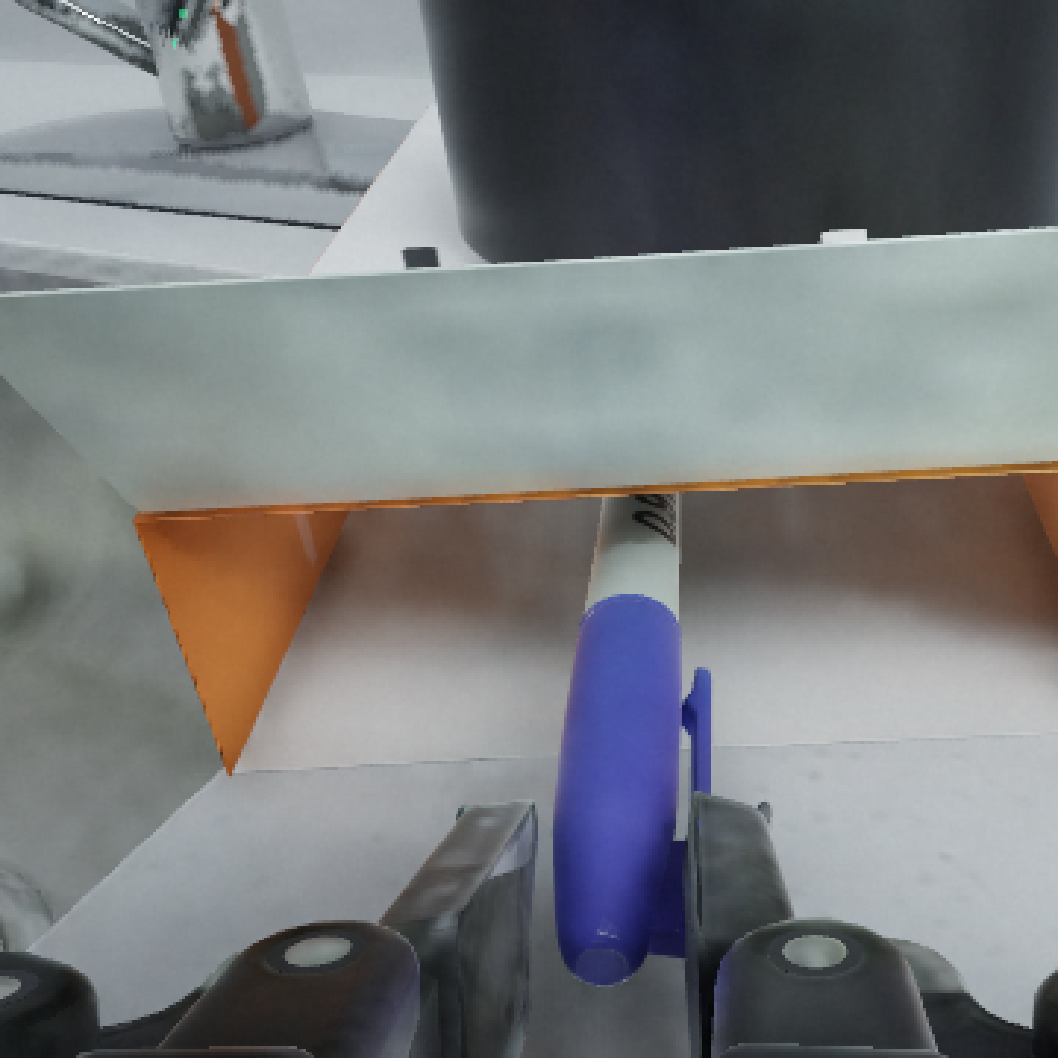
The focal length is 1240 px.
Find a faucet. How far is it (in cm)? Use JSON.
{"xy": [201, 92], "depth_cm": 37.3}
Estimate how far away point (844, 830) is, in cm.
15.6
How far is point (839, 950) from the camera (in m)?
0.077
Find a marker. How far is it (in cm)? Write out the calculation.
Position in the image: (624, 562)
Opposite edges: (593, 556), (678, 556)
Apparent size = 678 - 593 = 85 px
Physical size ≈ 1.1 cm
Distance = focal length · physical size / apparent size = 1240 · 1.1 / 85 = 16.0 cm
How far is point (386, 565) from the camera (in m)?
0.213
